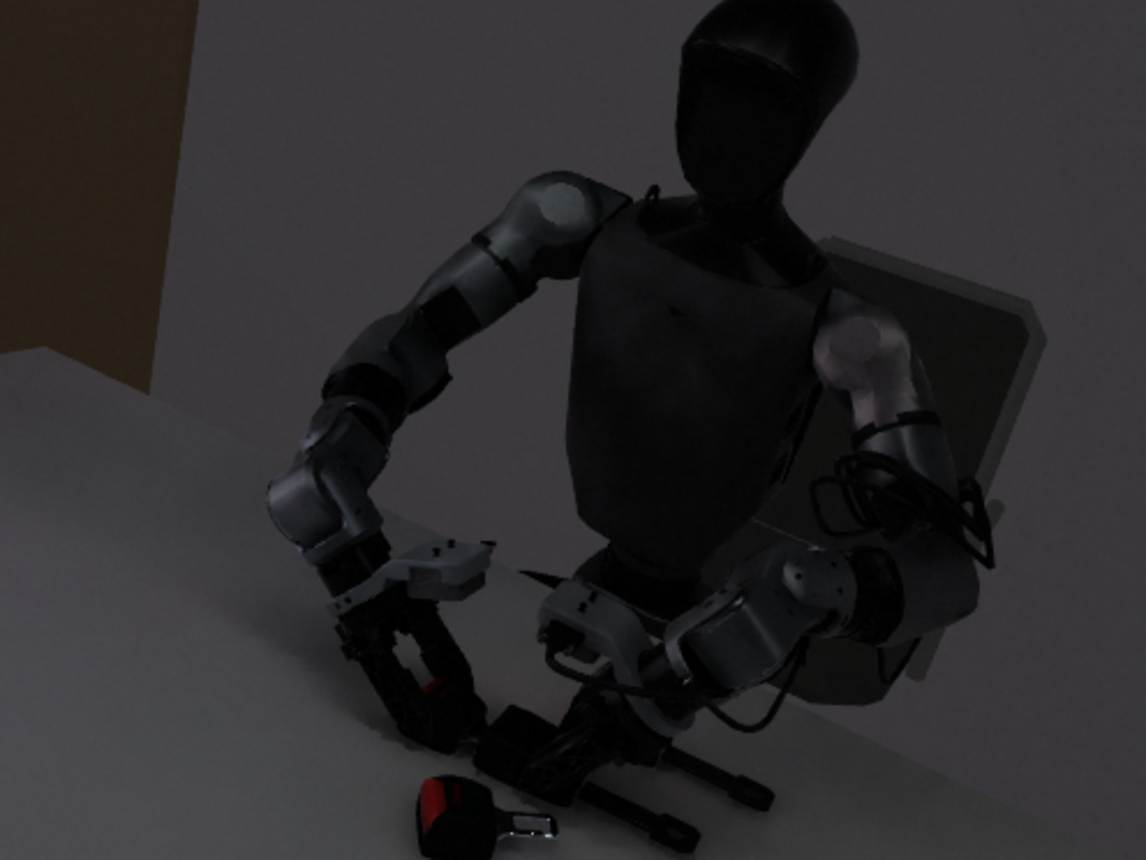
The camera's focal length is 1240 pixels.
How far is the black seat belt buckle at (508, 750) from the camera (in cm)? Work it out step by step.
True size ≈ 5.5 cm
Endpoints: (487, 776), (538, 716)
Apparent size = √((538 − 487)² + (776 − 716)²) = 79 px
Distance from the camera = focal length × true size ÷ apparent size = 1240 × 5.5 ÷ 79 = 86.3 cm
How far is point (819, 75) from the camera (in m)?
0.842
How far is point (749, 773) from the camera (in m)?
0.922
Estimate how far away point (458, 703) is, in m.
0.855
